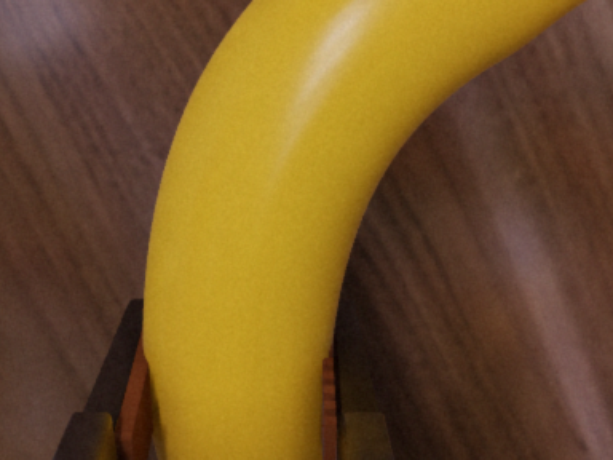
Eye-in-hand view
camera to point <99, 275> distance pls
In meters, please. A rough figure will do. Just the number.
0.27
camera to point <585, 10> distance pls
In meters, please. A rough figure will do. Just the number.
0.28
camera to point <316, 288> distance pls
In meters, please. A rough figure will do. Just the number.
0.15
camera to point <16, 53> distance pls
In meters, please. A rough figure will do. Just the number.
0.25
camera to point <193, 294> distance pls
In meters, please. A rough figure will do. Just the number.
0.15
camera to point <190, 227> distance pls
In meters, please. A rough figure will do. Just the number.
0.15
